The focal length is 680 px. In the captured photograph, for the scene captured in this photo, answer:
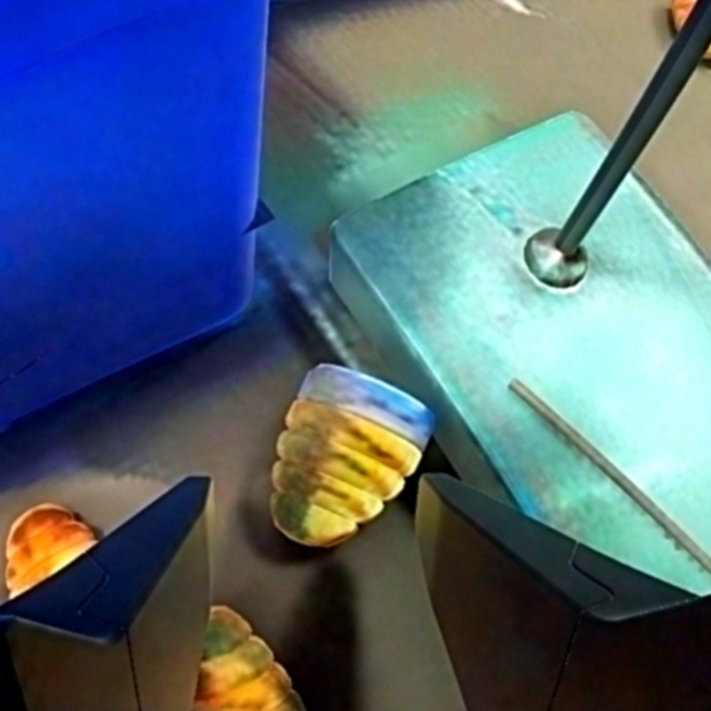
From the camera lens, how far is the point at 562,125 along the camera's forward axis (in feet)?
0.500

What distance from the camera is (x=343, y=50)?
0.608 feet

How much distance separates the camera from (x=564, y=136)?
15.1 centimetres

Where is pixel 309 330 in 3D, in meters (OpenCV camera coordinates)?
(-0.010, -0.006, 0.151)

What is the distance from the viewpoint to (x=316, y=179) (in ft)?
0.548

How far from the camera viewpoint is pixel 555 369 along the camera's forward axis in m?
0.127

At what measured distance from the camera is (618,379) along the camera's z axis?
5.00 inches

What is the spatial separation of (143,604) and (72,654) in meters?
0.019

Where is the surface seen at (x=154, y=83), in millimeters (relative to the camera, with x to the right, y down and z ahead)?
(-21, -31, 70)

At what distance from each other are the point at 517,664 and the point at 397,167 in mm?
128

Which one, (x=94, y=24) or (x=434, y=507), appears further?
(x=434, y=507)

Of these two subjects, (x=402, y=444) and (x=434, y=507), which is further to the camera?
(x=402, y=444)

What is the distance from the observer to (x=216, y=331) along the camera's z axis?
0.150 metres

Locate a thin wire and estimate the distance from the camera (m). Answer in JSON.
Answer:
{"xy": [613, 470], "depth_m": 0.117}

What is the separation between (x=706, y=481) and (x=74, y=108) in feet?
0.404

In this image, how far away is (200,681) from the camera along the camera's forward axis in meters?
0.108

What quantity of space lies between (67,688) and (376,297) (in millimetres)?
99

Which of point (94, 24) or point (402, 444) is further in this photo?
point (402, 444)
